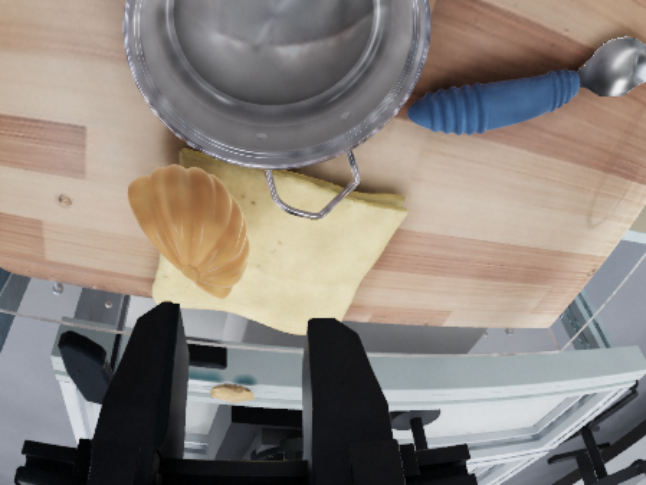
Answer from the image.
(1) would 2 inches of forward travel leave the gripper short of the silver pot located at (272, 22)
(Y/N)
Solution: Y
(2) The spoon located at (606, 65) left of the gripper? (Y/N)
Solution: N
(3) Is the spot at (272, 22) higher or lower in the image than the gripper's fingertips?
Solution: higher
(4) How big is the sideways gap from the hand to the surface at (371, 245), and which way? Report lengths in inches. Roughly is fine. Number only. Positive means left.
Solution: -2
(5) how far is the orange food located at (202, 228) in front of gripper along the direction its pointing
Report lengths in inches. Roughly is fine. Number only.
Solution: 2
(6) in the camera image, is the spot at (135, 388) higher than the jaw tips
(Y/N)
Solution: N
